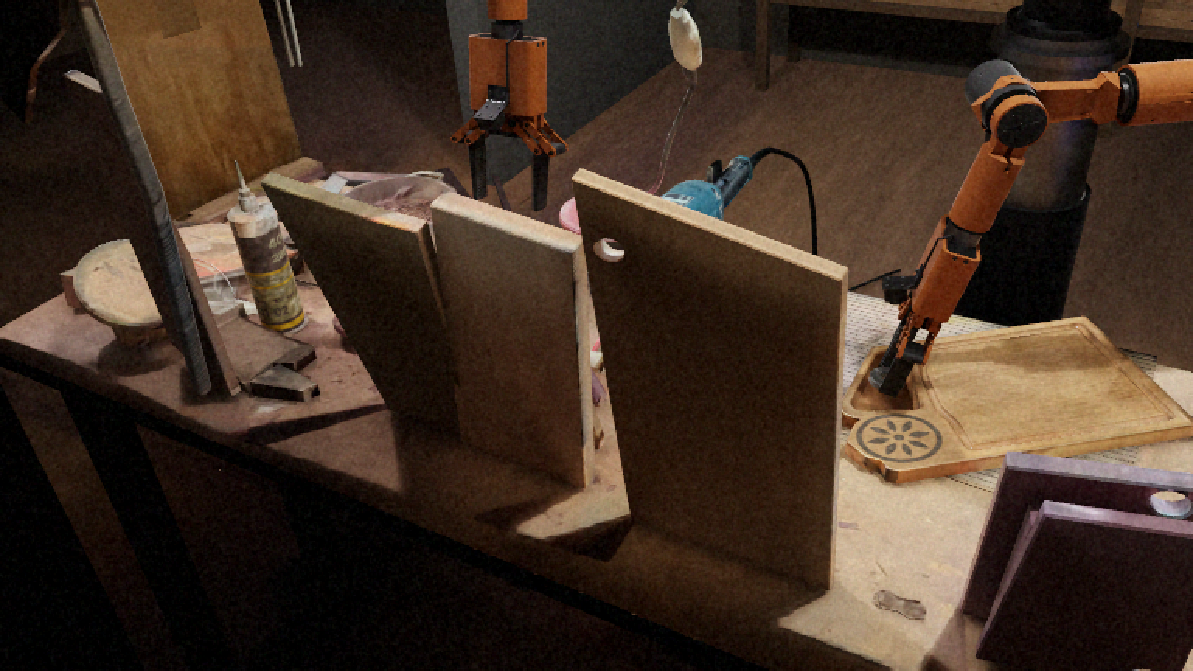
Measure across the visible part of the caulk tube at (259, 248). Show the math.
Real size ≈ 6.0 cm
Endpoints: (239, 255), (284, 241)
Size in pixels = √((284 - 239)² + (255 - 241)²) = 47 px
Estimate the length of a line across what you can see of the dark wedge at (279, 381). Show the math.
Real size ≈ 8.3 cm
Endpoints: (255, 378), (318, 386)
Size in pixels = √((318 - 255)² + (386 - 378)²) = 64 px
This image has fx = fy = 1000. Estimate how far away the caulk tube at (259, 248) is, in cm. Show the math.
Distance = focal length × real size / size in pixels = 1000 × 6.0 / 47 = 127.7 cm
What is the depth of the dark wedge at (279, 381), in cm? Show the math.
Distance = focal length × real size / size in pixels = 1000 × 8.3 / 64 = 129.7 cm
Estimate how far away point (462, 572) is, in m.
2.169
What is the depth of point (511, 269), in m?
0.877
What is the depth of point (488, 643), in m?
2.007
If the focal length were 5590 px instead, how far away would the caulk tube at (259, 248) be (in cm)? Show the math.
Distance = focal length × real size / size in pixels = 5590 × 6.0 / 47 = 713.6 cm
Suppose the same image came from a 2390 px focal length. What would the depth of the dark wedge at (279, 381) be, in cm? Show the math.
Distance = focal length × real size / size in pixels = 2390 × 8.3 / 64 = 310.0 cm
